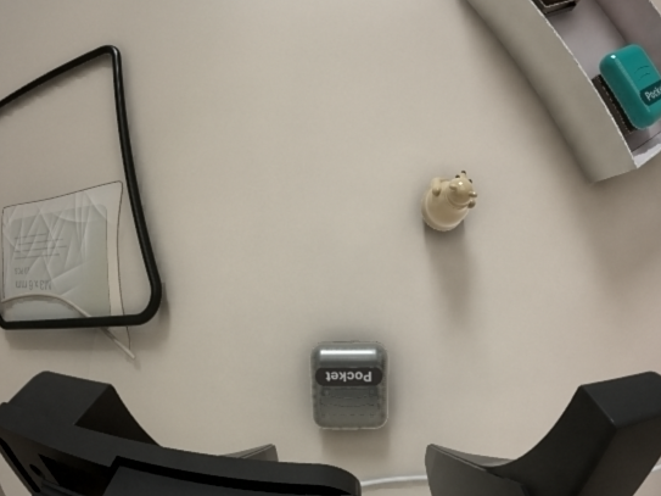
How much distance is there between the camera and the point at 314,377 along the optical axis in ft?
0.57

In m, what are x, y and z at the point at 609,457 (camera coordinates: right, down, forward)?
(0.041, 0.031, 0.036)

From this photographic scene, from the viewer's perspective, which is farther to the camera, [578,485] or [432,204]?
[432,204]

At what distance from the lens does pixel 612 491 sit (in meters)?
0.04

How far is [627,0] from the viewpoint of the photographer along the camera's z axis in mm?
153

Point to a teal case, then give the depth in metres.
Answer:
[648,100], 0.139 metres

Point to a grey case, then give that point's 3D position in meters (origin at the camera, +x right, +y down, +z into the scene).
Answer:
[349,366], at (0.009, 0.058, 0.171)

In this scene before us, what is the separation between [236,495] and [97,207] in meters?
0.23

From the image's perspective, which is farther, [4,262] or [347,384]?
[4,262]

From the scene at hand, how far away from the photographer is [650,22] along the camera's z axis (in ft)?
0.48

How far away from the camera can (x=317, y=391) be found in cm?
17.3

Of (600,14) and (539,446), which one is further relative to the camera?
(600,14)

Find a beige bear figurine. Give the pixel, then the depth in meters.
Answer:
[455,204], 0.153 meters

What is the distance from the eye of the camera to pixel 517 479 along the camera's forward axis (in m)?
0.06

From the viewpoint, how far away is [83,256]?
0.676 ft

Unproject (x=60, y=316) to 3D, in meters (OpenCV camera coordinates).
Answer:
(-0.194, 0.046, 0.207)

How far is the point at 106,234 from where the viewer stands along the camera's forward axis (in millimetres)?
205

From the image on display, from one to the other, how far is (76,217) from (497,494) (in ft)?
0.88

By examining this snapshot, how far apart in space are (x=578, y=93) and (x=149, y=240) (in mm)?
255

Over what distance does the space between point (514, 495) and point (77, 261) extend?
0.861ft
